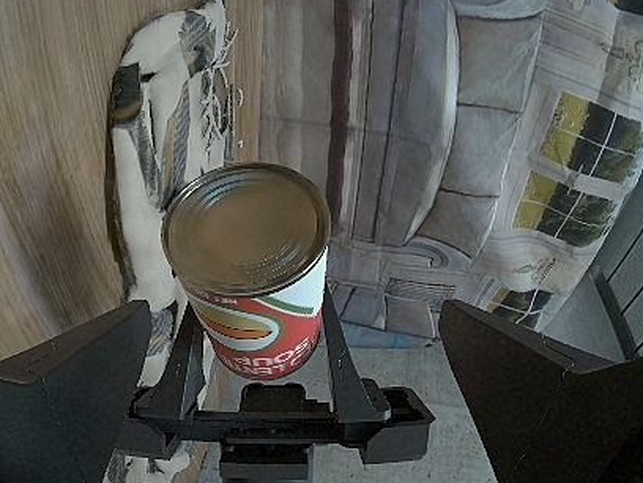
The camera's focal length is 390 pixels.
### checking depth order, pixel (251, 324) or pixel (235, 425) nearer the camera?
pixel (251, 324)

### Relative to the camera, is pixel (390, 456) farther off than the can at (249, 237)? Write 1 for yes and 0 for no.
1

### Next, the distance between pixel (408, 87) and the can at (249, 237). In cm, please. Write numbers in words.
sixty-one centimetres

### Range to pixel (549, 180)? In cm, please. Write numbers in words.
seventy-five centimetres

